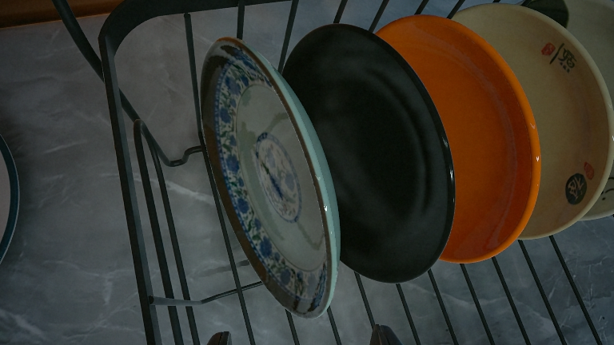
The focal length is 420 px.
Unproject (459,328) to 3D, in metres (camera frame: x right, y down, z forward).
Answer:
(0.112, 0.115, 0.310)

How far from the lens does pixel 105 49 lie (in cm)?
15.7

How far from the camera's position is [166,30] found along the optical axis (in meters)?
0.35

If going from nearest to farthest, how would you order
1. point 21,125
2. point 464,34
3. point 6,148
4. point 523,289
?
1. point 464,34
2. point 6,148
3. point 21,125
4. point 523,289

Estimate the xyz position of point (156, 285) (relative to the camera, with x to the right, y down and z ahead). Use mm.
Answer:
(-99, 74, 277)

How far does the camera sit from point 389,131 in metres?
0.23

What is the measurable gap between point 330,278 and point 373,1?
0.32 m

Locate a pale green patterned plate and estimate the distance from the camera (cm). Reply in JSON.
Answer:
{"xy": [294, 265], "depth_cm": 24.5}

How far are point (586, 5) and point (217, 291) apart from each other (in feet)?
0.94

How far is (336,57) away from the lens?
234 millimetres

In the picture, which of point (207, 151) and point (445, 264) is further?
point (445, 264)

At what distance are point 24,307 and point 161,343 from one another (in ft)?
0.57

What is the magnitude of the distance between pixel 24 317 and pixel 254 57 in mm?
218

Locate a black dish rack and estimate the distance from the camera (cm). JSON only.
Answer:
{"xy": [108, 39], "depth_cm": 16.2}

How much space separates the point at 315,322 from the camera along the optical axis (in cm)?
29.1

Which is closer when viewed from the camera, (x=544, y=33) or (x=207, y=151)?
(x=544, y=33)

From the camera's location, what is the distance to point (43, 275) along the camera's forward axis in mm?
266

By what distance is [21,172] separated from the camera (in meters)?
0.28

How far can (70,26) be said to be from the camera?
156 millimetres
